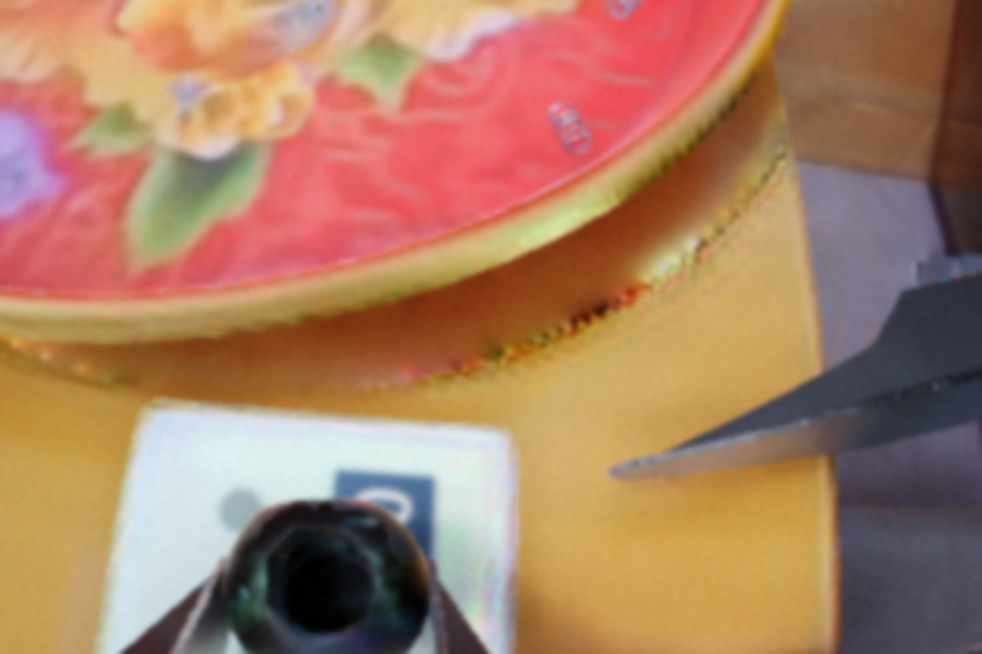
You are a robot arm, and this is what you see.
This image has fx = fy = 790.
The approach-axis offset between the TCP and the red round tray at x=317, y=39 is 0.080 m.
On the wrist cam picture, the red round tray at x=317, y=39 is away from where the fingers aim, vertically, by 0.051 m up.
Taken left-right from the claw, the red round tray at x=317, y=39 is located 0.008 m to the left.
